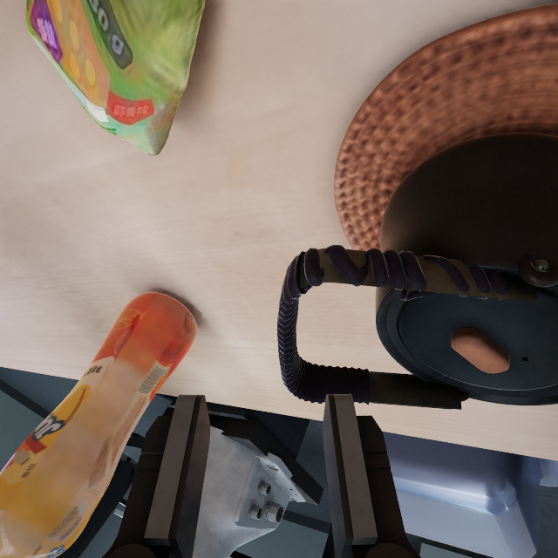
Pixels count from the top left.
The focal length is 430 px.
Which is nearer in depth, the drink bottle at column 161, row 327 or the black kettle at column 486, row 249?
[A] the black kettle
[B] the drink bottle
[A]
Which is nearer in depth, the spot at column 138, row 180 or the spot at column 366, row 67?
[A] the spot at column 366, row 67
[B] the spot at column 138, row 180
[A]
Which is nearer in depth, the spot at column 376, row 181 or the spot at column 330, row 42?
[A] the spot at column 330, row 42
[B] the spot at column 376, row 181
[A]
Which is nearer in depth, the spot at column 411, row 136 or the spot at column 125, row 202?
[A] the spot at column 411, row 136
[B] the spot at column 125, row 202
[A]
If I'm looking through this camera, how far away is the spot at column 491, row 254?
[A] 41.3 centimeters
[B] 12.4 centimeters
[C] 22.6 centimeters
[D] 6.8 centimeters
[B]
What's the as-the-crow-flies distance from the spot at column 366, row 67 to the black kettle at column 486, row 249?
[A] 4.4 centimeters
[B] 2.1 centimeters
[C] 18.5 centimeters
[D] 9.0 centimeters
[D]
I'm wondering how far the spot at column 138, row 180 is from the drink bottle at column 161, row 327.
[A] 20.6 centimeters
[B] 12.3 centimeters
[B]
